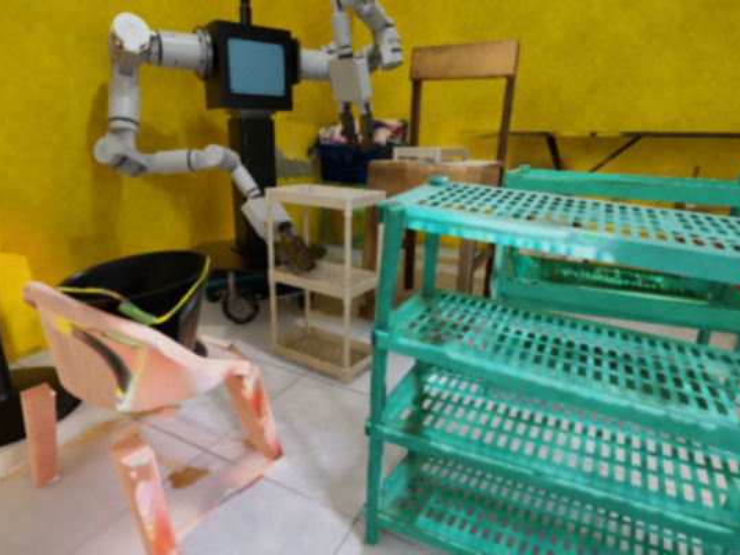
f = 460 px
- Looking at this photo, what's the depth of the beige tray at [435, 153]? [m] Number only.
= 1.65
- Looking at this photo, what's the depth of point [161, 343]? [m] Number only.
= 0.73
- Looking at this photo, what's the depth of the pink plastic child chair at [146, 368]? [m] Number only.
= 0.75
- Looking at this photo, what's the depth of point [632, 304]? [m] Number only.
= 1.14
